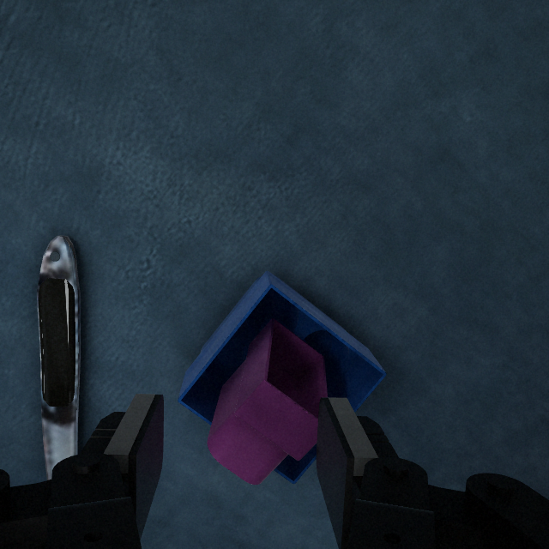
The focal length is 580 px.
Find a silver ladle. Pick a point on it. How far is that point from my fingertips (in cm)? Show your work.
Where the fingertips would meet: at (241, 438), depth ~ 15.1 cm
Silver ladle: at (63, 381), depth ~ 28.1 cm
Ahead = object depth - fingertip depth = 28.1 - 15.1 = 13.0 cm
Right of the fingertips ~ -9.3 cm
Down from the fingertips ~ 0.9 cm
Total distance = sqrt(ahead**2 + right**2 + down**2) = sqrt(13.0**2 + (-9.3)**2 + 0.9**2) = 16.0 cm
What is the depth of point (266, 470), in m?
0.222
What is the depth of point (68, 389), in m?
0.282
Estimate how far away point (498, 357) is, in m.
0.305
